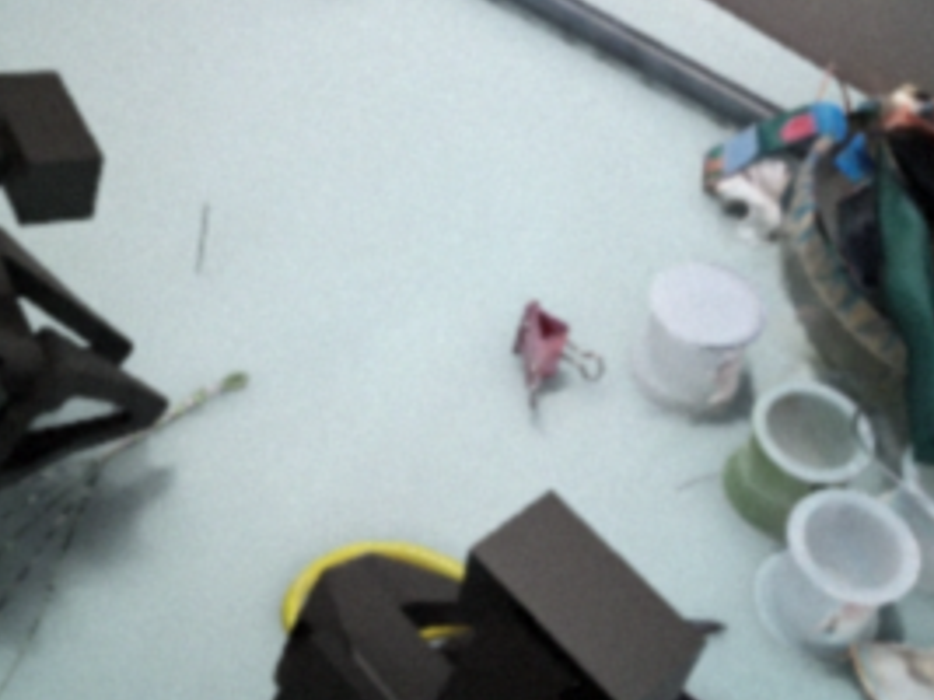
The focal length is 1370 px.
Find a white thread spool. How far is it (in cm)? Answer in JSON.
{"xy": [673, 358], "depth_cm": 56.7}
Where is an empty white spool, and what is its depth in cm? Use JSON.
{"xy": [869, 561], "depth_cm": 52.4}
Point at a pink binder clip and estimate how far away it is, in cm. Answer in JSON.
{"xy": [540, 348], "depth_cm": 56.2}
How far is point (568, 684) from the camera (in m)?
0.249
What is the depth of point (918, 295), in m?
0.525
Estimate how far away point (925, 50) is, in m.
0.709
